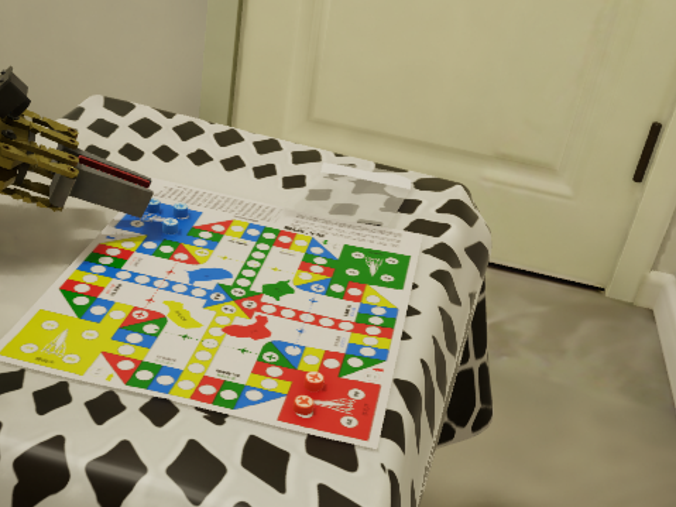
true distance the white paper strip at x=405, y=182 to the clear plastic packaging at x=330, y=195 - 3.0 in.
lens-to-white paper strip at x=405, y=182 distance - 31.3 in.
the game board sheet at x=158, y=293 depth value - 23.6 in.
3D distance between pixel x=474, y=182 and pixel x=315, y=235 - 40.5 in.
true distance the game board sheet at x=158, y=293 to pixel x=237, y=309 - 2.2 in.
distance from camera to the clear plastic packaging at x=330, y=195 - 30.1 in.
